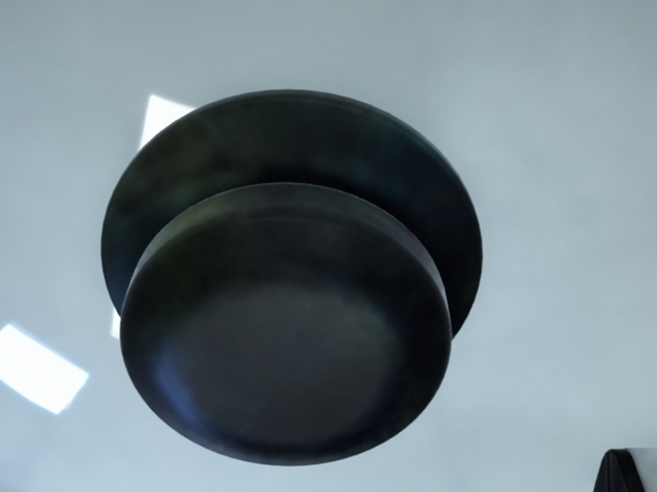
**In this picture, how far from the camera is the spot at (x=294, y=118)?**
Estimated at 5 inches.

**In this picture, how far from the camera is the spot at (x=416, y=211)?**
Estimated at 5 inches.

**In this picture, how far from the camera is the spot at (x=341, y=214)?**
Estimated at 4 inches.

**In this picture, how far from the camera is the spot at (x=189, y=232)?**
Estimated at 4 inches.

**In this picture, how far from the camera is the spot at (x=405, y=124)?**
Estimated at 5 inches.

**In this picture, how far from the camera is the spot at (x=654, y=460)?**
Estimated at 4 inches.

